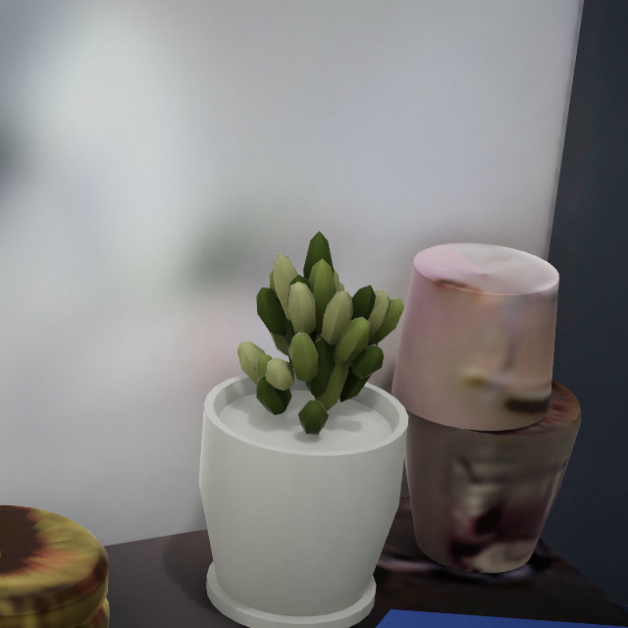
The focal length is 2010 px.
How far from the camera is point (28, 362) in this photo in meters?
0.700

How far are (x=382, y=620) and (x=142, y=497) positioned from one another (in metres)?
0.114

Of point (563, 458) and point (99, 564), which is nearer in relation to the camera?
point (99, 564)

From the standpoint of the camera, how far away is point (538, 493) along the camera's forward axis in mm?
723

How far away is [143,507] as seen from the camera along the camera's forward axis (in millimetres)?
743

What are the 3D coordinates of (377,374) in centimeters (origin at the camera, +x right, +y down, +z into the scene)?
(2.4, 2.3, 76.7)

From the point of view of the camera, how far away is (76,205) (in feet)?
2.249

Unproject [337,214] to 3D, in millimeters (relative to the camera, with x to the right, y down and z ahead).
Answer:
(8, -36, 732)

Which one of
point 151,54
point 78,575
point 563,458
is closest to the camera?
point 78,575

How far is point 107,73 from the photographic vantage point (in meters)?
0.672

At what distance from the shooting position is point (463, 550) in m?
0.733

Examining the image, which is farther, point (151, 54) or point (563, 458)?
point (563, 458)

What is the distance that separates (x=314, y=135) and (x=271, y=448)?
123mm

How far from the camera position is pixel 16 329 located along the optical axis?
69.3 centimetres

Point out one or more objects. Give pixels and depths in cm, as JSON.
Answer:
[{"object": "white plant pot", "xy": [268, 430], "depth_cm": 68.4}, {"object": "pinkish cup", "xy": [445, 373], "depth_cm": 70.4}]

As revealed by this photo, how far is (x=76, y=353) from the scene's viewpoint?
2.319 ft

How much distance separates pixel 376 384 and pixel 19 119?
0.184 m

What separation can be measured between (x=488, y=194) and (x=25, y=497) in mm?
205
